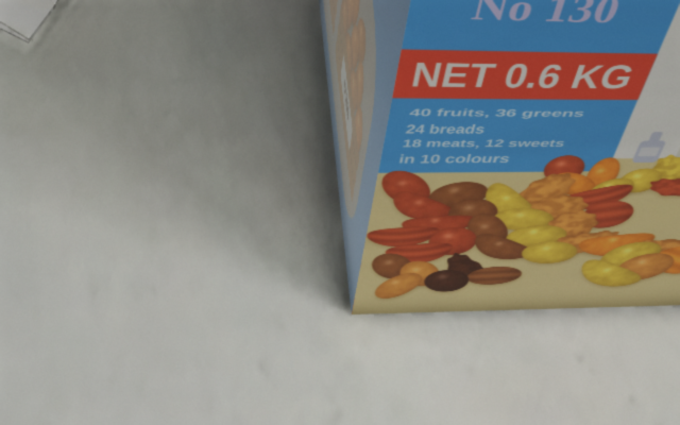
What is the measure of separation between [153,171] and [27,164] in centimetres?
4.4

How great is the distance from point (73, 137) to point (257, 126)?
0.065 meters

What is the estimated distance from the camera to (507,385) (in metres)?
0.434

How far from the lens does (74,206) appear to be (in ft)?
1.512

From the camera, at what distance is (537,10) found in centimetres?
33.2

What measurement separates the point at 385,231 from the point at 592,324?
0.089 meters

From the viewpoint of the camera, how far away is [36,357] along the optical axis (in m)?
0.426

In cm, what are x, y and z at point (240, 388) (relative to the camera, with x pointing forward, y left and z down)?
(42.5, 3.1, 5.5)

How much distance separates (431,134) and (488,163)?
0.022 metres

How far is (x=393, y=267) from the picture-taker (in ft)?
1.387

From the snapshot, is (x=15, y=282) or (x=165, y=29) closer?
(x=15, y=282)

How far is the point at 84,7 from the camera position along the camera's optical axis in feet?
1.691

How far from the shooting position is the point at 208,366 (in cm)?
42.9

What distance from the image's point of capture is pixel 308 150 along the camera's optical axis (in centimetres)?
48.4

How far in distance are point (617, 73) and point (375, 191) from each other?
0.257 ft

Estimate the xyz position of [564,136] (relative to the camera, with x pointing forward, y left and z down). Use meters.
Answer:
(0.375, -0.062, -0.021)

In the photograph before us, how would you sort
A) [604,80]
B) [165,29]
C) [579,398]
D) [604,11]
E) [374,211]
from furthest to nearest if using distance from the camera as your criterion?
[165,29], [579,398], [374,211], [604,80], [604,11]

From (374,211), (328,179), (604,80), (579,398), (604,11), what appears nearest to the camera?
(604,11)

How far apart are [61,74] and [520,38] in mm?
214

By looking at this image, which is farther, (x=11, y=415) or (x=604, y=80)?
(x=11, y=415)

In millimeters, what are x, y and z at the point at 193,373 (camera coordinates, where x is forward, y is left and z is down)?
(427, 46, 51)

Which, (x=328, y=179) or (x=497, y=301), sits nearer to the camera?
(x=497, y=301)

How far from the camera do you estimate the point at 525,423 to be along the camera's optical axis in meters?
0.426
